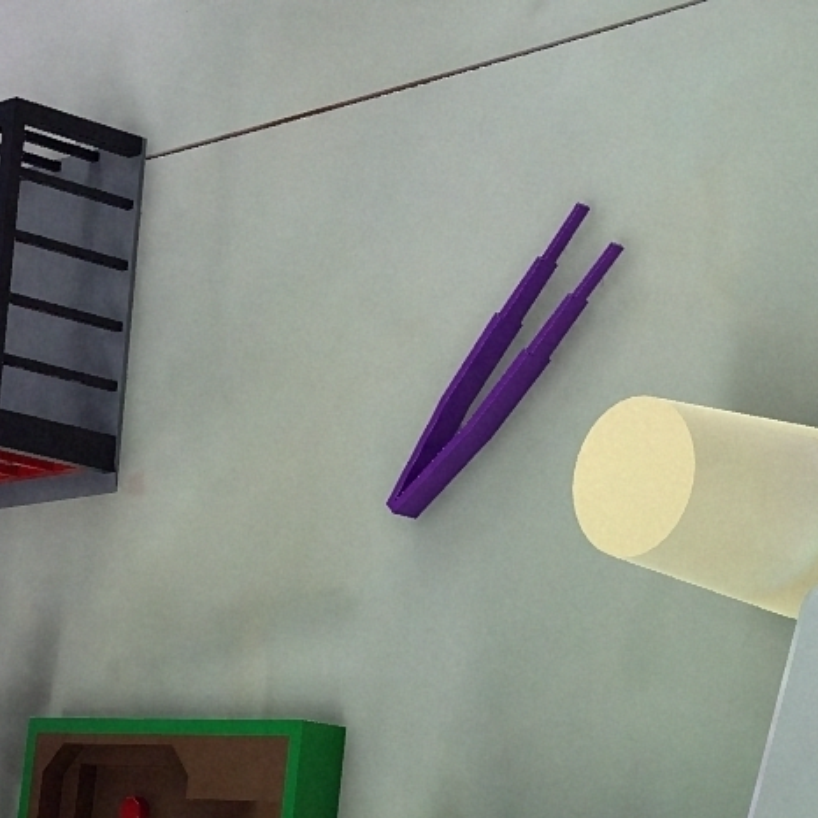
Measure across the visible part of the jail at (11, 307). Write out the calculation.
Physical span: about 17.8 cm
Edges: (11, 98), (11, 507)
Span in pixels = 507 - 98 = 409 px
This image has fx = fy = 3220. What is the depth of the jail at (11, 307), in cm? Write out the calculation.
Depth = focal length * physical span / span in pixels = 3220 * 17.8 / 409 = 140.1 cm
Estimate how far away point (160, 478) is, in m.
1.289
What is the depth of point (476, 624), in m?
1.143
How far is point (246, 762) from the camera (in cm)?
118.3
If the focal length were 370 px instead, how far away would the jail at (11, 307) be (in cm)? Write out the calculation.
Depth = focal length * physical span / span in pixels = 370 * 17.8 / 409 = 16.1 cm
